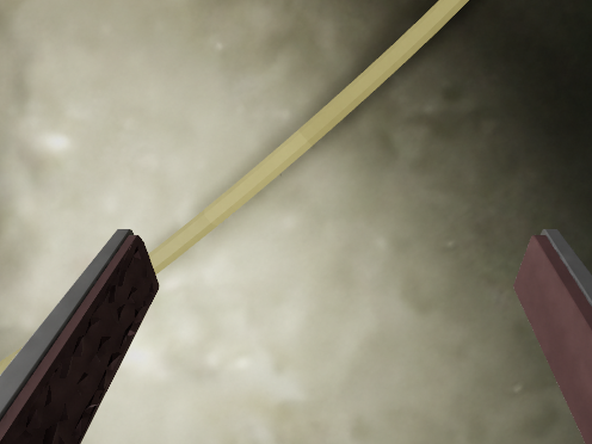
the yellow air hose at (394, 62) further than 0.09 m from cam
yes
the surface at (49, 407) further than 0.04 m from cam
yes
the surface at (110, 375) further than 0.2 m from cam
no
